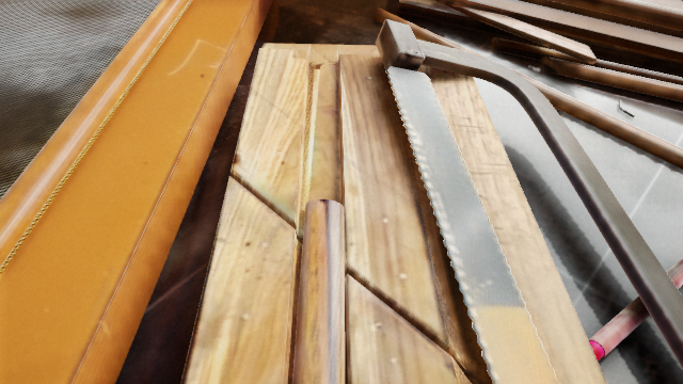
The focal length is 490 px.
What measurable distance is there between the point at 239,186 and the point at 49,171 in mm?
95

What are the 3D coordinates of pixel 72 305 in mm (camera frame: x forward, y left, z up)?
(195, 107, -45)

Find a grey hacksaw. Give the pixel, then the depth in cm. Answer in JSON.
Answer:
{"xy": [424, 117], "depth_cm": 26.6}

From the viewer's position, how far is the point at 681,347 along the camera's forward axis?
20.7 cm

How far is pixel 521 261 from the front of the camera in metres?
0.215

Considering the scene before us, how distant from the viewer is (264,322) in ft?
0.592

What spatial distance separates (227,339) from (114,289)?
6.0 cm

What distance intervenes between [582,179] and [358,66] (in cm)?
15.1

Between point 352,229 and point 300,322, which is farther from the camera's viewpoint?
point 352,229

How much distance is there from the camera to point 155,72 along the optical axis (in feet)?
1.062

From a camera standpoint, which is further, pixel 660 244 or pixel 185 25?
pixel 185 25

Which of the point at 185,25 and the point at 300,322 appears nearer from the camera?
the point at 300,322

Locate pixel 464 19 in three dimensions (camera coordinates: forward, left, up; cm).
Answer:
(44.9, -11.2, 15.7)

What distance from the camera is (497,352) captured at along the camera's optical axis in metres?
0.176

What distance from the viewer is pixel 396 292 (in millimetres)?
194

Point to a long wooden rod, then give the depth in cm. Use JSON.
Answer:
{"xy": [656, 144], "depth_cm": 32.8}

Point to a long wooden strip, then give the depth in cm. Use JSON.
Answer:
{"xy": [510, 24], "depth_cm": 42.5}

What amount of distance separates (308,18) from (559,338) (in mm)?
371

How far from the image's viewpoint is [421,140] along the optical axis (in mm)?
251

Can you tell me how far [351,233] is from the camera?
216 millimetres
